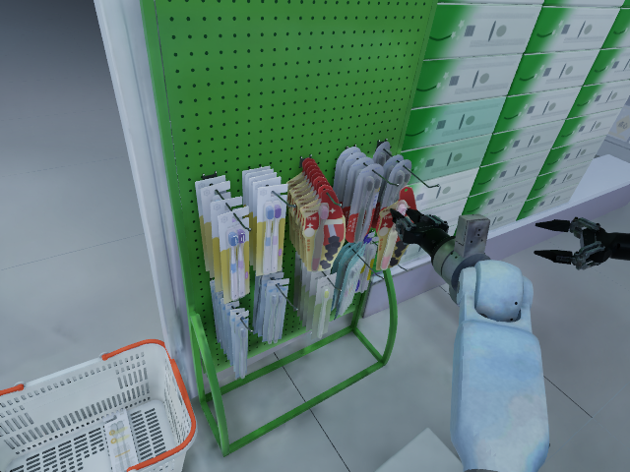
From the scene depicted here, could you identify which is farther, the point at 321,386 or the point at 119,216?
the point at 119,216

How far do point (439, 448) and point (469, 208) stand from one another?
2.815 feet

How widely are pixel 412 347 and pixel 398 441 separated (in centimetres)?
36.4

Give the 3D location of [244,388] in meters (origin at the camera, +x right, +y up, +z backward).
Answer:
(-0.228, -0.497, -1.286)

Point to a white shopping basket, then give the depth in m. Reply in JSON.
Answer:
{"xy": [157, 428], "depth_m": 1.161}

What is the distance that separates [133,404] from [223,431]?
348 millimetres

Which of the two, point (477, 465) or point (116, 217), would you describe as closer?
point (477, 465)

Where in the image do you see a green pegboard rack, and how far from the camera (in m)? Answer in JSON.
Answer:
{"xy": [228, 102], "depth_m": 0.717}

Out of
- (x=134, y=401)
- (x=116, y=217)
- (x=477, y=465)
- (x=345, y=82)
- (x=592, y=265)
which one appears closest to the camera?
(x=477, y=465)

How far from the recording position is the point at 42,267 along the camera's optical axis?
162.3 centimetres

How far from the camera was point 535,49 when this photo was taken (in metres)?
1.171

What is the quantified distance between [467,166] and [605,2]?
0.624m

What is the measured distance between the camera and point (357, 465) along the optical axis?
1132 mm

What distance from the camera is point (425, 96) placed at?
105.0 centimetres

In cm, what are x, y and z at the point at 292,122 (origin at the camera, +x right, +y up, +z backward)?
(-4.6, 23.5, -81.7)

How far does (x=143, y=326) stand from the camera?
1440 mm

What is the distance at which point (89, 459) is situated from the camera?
1074 mm

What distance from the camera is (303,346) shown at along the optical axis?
56.56 inches

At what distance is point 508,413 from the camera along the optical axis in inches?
17.22
